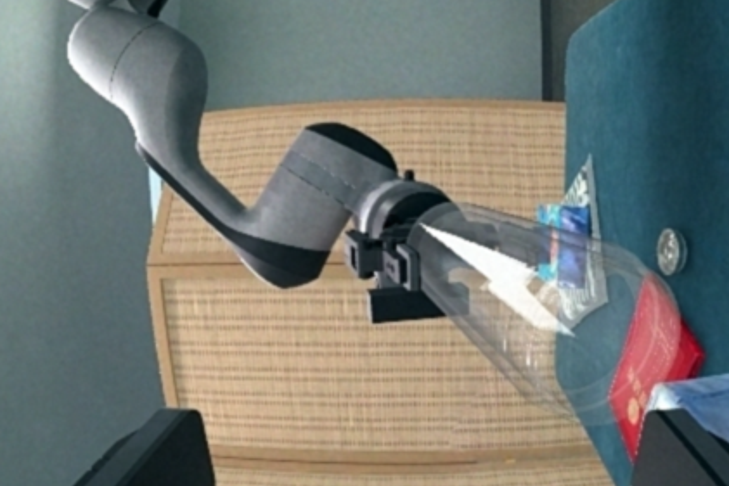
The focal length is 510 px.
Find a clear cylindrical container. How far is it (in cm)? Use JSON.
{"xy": [608, 305], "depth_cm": 21.4}
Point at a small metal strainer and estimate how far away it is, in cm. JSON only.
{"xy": [672, 258], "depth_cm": 52.6}
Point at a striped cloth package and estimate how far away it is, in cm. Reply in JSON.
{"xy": [574, 198], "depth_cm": 85.9}
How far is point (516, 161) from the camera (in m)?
1.250
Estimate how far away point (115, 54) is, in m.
0.423
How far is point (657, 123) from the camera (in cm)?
54.2
